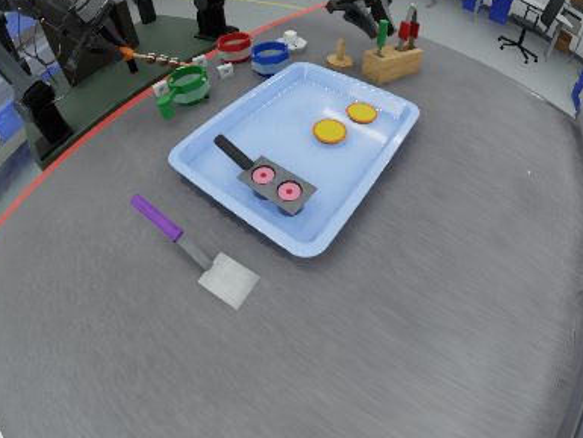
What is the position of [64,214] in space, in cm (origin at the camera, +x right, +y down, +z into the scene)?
(-37.9, 0.1, 37.0)

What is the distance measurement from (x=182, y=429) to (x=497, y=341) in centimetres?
36.3

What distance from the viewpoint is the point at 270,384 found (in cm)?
25.6

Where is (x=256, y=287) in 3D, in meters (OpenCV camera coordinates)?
(-0.039, 0.077, 0.311)

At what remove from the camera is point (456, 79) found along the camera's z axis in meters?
0.532

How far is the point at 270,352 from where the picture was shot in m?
0.274

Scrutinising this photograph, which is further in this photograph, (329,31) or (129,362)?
(329,31)

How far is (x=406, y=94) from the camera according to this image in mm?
492

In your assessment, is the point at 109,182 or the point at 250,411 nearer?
the point at 250,411

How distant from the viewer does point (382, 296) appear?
29.9 cm

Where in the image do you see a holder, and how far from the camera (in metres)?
(402, 64), 0.496 metres

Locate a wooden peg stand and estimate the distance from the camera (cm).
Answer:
[336, 61], 54.0 cm

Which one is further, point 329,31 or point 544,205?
point 329,31

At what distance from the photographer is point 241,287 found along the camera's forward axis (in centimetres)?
31.0

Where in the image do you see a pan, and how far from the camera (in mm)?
(288,206), 326 mm

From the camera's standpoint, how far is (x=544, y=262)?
29.7 centimetres

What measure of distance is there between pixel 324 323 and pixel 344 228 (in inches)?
4.71

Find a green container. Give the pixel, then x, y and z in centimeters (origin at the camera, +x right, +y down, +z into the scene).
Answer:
(193, 90), at (-18.1, -23.0, 45.7)

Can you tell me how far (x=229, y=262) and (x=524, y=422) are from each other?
16.47 inches

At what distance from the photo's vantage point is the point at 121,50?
39.5 centimetres

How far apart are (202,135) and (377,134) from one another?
10.91 inches

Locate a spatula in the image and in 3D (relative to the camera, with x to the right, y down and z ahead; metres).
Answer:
[236,287], at (-0.061, 0.077, 0.310)
